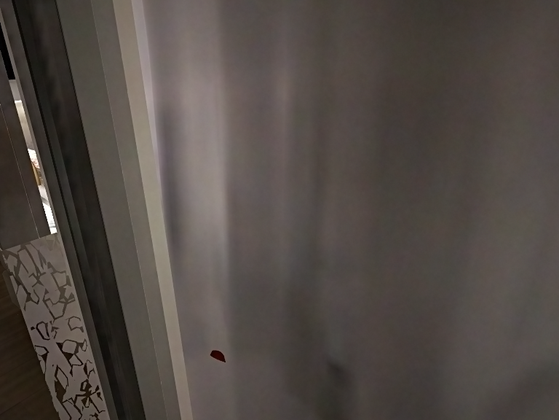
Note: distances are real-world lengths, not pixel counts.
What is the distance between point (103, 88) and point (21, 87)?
0.349ft

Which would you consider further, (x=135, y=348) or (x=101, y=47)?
(x=135, y=348)

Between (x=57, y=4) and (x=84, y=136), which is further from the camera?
(x=84, y=136)

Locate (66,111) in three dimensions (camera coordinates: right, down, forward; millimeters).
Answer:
(-198, -92, 369)

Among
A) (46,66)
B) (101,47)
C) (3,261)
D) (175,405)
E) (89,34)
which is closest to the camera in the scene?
(89,34)

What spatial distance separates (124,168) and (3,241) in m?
0.417

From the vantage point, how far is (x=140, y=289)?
450 millimetres

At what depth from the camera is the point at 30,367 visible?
5.182ft

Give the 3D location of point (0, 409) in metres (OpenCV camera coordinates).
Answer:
(-0.991, 0.707, 1.404)

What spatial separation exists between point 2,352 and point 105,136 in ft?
5.769

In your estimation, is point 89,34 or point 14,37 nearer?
point 89,34

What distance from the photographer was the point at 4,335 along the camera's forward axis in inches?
69.03

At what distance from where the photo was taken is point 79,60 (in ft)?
1.117

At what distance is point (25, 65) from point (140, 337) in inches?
12.27

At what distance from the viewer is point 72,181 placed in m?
0.414

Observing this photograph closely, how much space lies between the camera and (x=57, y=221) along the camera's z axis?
457mm

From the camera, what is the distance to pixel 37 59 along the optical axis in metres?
0.372

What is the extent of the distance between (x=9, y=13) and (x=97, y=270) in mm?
266

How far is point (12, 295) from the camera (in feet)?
6.042

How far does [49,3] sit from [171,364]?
0.496 m

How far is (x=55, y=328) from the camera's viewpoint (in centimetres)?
158.7

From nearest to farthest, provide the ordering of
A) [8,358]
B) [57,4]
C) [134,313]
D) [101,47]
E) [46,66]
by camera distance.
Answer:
1. [57,4]
2. [46,66]
3. [101,47]
4. [134,313]
5. [8,358]

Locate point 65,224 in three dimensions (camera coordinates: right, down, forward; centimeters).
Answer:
(-23.8, 1.6, 44.1)
